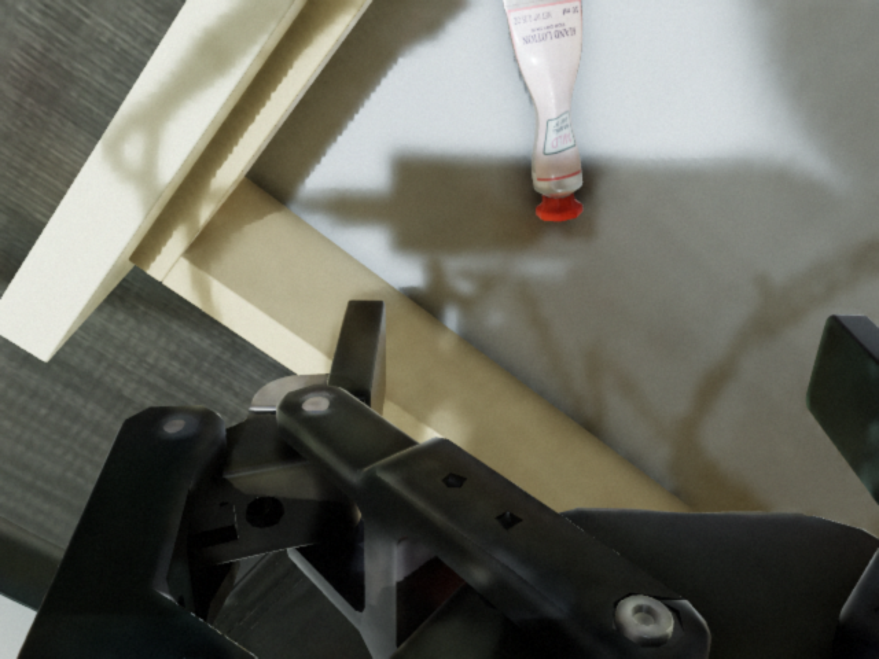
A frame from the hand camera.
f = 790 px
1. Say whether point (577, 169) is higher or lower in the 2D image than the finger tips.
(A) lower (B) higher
(B) higher
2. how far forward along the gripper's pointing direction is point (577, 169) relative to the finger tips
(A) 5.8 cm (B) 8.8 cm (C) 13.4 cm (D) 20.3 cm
(C) 13.4 cm
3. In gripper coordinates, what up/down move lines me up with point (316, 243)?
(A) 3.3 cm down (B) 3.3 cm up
(A) 3.3 cm down
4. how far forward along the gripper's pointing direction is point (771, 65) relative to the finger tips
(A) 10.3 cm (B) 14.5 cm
(B) 14.5 cm
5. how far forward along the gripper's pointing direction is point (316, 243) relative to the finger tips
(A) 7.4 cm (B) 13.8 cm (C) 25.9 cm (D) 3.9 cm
(B) 13.8 cm
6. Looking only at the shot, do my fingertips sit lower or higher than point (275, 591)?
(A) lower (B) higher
(B) higher
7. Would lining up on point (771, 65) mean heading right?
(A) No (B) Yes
(B) Yes
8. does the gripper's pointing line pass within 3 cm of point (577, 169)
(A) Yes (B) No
(A) Yes
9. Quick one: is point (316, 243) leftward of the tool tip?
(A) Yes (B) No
(A) Yes
